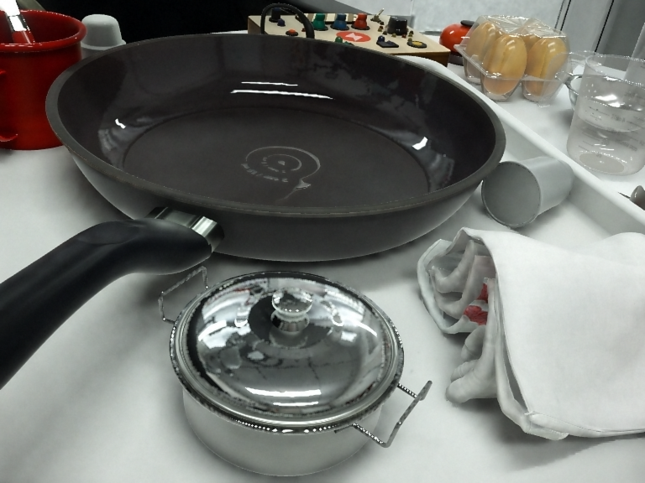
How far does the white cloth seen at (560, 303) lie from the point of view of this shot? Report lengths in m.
0.282 m
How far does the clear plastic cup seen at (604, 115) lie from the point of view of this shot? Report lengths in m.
0.516 m
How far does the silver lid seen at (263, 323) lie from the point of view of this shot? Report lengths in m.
0.262 m
